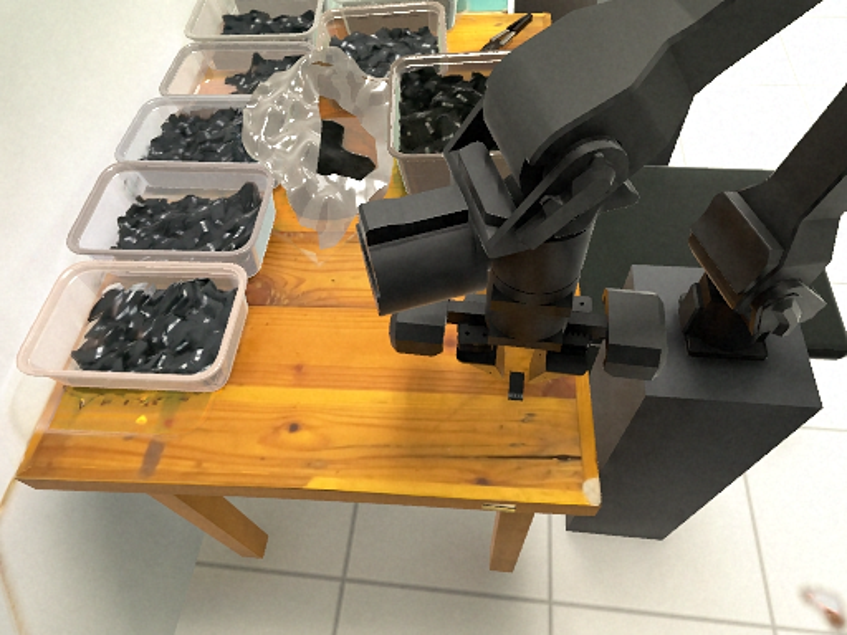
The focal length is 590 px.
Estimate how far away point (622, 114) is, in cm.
24.0
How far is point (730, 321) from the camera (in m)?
0.469
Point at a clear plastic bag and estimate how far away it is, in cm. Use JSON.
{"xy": [275, 139], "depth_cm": 60.1}
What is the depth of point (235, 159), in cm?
62.7
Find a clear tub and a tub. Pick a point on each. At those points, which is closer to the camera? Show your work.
Clear tub: pixel (346, 22), depth ≈ 76.6 cm
Tub: pixel (68, 333), depth ≈ 54.2 cm
Compare the depths: 54.2 < 76.6
Answer: tub
